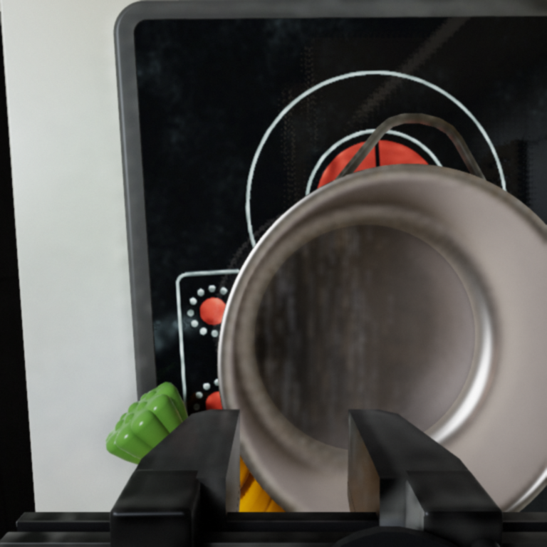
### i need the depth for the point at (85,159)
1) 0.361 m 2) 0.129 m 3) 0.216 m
3

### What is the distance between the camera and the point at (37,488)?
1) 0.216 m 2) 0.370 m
1

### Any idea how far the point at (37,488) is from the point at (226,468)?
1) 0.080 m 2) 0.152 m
2

